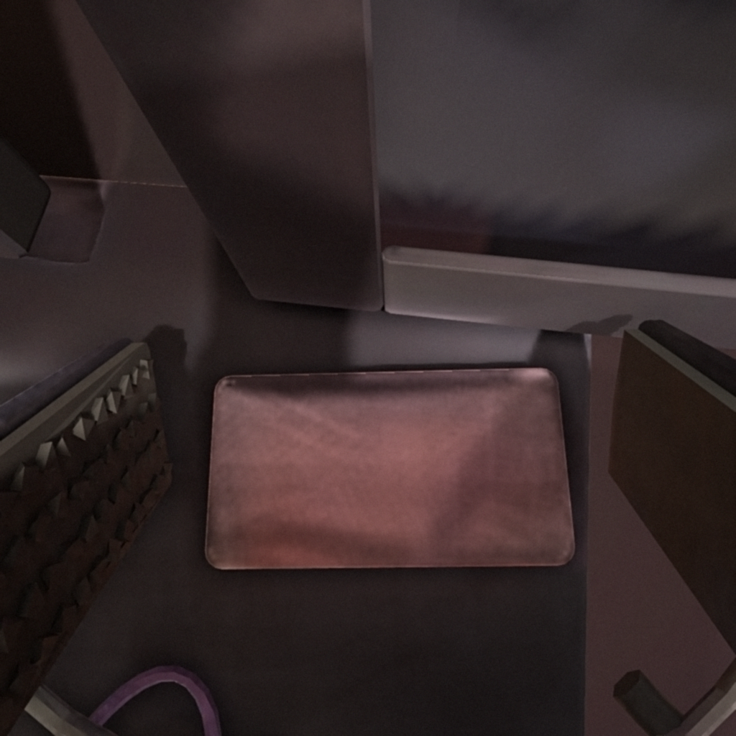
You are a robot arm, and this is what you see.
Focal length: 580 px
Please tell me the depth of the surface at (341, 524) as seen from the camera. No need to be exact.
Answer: about 0.10 metres
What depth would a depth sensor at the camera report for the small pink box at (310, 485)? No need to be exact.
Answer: about 0.10 metres
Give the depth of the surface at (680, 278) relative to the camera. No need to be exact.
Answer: about 0.08 metres
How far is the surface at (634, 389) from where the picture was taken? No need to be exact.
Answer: about 0.08 metres
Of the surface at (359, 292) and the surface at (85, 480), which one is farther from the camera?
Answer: the surface at (359, 292)
